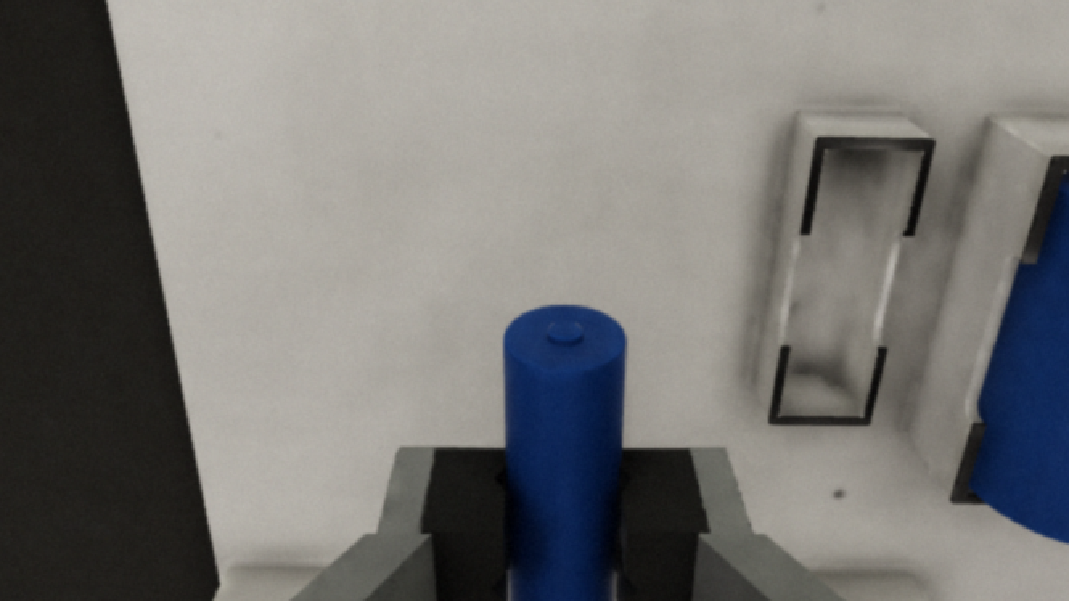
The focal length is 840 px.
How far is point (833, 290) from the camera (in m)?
0.152
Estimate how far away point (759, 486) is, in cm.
17.3
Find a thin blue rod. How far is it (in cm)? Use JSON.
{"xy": [563, 426], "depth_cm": 9.7}
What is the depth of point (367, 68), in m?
0.135
